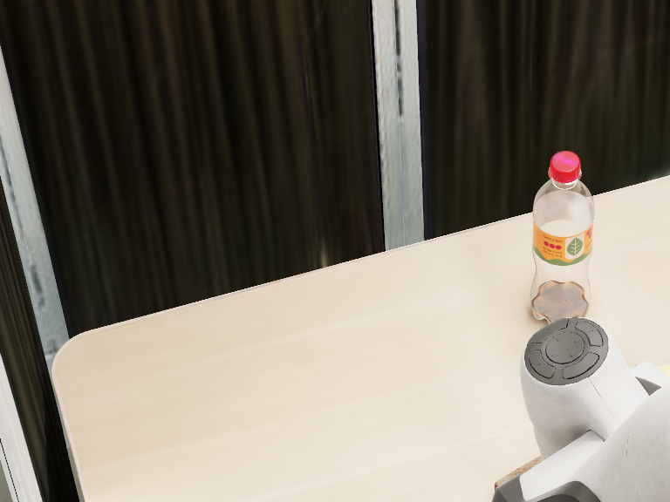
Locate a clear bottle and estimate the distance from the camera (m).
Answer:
(562, 234), 2.294 m

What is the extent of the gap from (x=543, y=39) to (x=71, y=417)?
2.726ft

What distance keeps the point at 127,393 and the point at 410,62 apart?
61.3 cm

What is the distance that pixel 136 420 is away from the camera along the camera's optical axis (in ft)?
7.829

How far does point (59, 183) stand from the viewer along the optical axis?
271.9cm

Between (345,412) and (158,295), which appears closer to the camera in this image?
(345,412)

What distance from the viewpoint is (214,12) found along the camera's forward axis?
8.523ft

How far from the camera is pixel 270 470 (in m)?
2.337

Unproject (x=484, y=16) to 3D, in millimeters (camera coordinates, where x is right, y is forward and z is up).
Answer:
(181, 2787, 283)

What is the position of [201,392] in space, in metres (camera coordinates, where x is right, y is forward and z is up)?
(-0.139, 2.404, -0.148)

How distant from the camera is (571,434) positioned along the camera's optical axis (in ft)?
6.114

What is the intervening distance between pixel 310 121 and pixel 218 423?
534 millimetres

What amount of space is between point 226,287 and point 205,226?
128 millimetres

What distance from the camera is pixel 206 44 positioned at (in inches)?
103.56

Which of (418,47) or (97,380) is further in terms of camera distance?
(418,47)

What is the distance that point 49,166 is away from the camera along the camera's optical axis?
2691 mm

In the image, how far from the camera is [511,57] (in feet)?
9.383

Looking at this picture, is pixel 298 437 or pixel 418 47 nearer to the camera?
pixel 298 437
